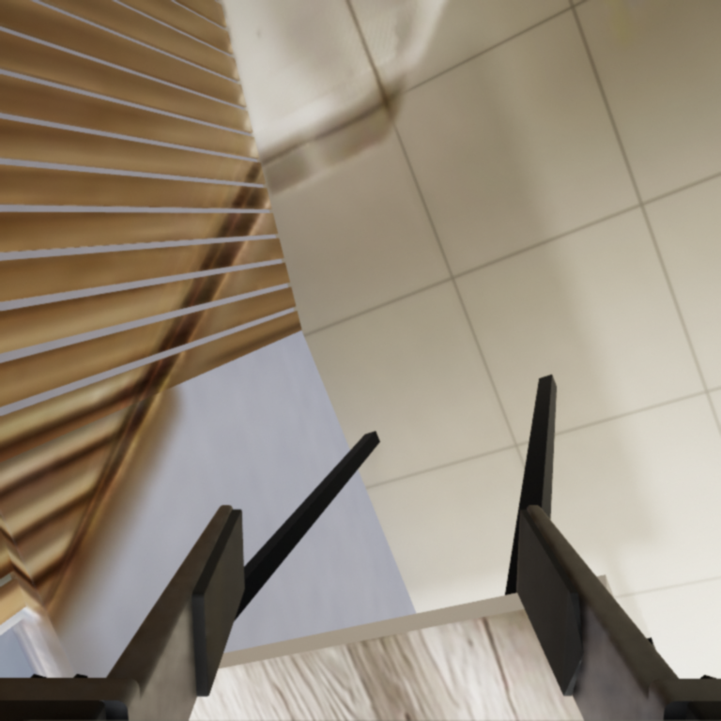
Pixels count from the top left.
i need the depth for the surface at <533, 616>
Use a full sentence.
By my estimate, the surface at <533, 616> is 19.1 centimeters from the camera.

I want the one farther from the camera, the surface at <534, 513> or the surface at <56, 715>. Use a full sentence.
As for the surface at <534, 513> and the surface at <56, 715>, the farther away is the surface at <534, 513>.

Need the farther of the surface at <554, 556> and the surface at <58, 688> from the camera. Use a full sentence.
Of the surface at <554, 556> and the surface at <58, 688>, the more remote from the camera is the surface at <554, 556>.

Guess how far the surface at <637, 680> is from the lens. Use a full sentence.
The estimated depth of the surface at <637, 680> from the camera is 12.5 centimeters.

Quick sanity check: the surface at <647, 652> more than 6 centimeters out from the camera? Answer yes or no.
yes

